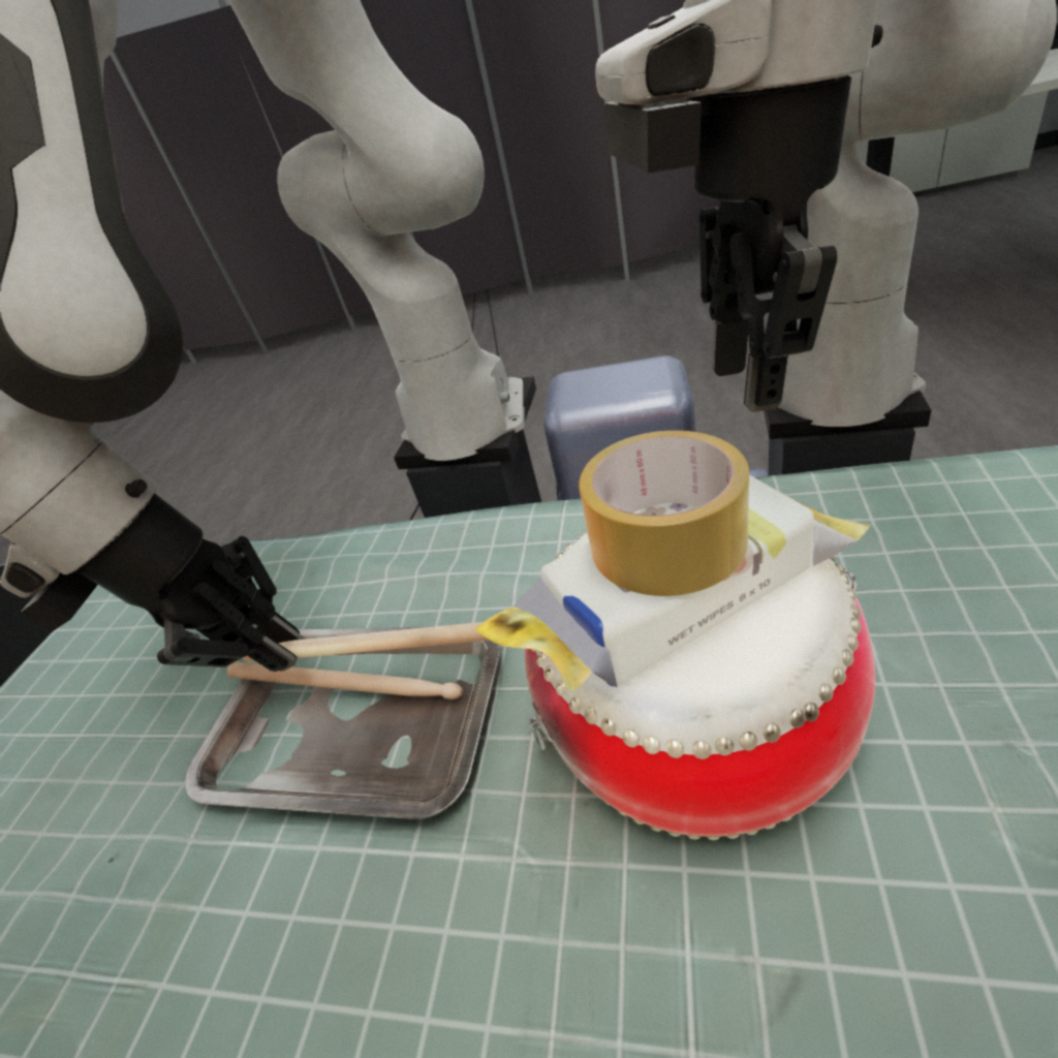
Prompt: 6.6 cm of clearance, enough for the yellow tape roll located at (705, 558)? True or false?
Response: False.

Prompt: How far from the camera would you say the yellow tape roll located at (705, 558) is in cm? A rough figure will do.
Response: Around 34 cm.

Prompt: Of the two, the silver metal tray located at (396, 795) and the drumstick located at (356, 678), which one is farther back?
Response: The drumstick.

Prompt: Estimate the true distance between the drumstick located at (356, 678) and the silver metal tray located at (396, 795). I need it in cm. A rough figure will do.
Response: Around 12 cm.

